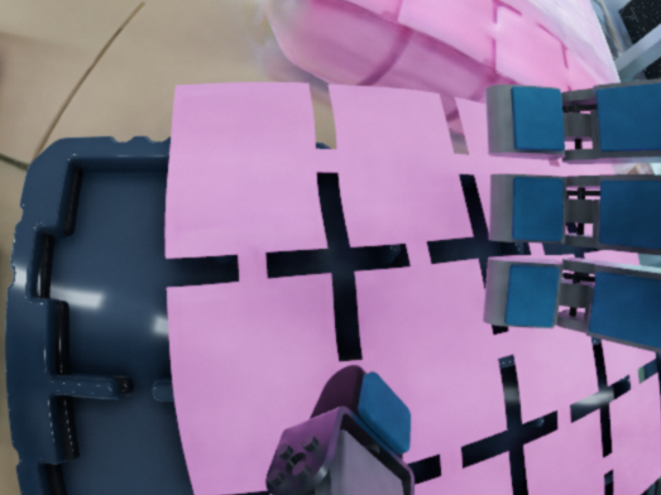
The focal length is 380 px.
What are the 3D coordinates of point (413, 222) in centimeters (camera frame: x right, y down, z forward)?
(4.2, -1.2, 18.9)

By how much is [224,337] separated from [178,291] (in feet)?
0.090

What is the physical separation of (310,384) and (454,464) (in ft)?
0.273

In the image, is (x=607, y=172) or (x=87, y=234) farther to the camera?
(x=607, y=172)

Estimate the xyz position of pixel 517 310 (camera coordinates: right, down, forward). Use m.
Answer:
(0.066, 0.023, 0.123)

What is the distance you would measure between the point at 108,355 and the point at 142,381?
2.0 cm

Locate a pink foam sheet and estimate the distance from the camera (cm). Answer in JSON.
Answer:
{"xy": [253, 392], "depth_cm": 15.0}

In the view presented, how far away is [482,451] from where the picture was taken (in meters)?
0.179

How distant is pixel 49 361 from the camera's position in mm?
133

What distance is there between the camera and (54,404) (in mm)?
131

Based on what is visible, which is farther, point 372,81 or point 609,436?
point 372,81

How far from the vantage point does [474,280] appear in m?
0.189

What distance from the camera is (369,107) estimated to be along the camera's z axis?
7.97 inches

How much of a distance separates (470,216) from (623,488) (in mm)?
232

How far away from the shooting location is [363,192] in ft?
0.611

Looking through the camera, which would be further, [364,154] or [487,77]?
[487,77]

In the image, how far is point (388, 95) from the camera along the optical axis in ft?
0.684

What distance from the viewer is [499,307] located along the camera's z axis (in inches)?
5.02
